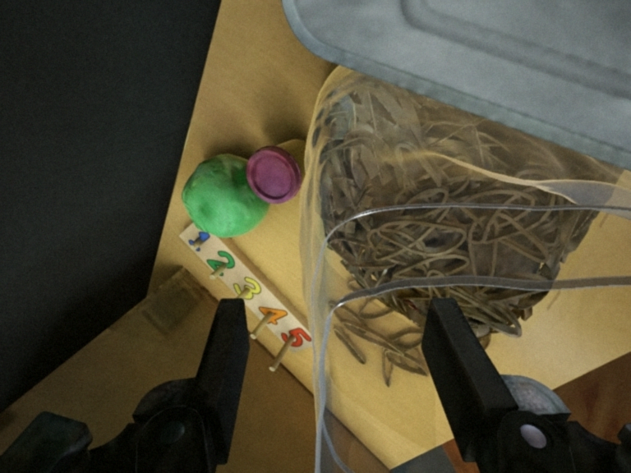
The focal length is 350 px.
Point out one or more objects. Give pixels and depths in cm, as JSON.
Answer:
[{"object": "green ball", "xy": [215, 187], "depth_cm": 30.9}, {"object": "wooden peg board", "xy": [252, 291], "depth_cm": 43.4}]

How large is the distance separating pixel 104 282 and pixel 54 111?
11.62 inches

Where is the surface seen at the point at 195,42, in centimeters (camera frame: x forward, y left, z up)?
(35.8, 12.2, 19.6)

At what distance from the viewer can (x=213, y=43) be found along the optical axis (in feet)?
1.044

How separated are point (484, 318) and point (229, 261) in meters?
0.304

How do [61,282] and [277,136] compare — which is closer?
[277,136]

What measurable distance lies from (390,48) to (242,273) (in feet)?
1.055

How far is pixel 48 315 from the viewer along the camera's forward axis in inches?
16.98

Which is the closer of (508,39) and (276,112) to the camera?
(508,39)

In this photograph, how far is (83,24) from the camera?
0.249 metres

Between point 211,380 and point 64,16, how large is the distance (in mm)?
276

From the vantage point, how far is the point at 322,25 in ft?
0.468

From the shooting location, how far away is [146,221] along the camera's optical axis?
0.496m

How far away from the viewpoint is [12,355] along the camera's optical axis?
1.368 ft

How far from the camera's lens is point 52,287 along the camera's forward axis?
0.403 metres

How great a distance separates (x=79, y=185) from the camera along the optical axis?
34.2 centimetres

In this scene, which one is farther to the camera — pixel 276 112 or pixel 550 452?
pixel 276 112

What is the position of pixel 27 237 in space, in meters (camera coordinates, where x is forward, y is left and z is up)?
(0.325, 0.264, -0.001)
